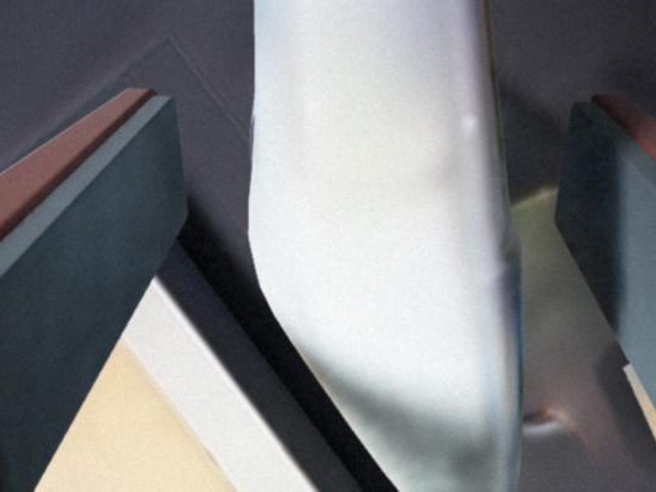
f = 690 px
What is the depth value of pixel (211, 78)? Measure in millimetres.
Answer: approx. 242 mm
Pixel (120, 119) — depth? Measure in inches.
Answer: approx. 3.5 in
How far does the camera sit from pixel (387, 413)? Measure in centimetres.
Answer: approx. 6.2 cm
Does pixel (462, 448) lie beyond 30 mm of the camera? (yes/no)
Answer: yes
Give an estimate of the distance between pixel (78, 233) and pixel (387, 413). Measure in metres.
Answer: approx. 0.034 m
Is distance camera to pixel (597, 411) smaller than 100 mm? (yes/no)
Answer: no
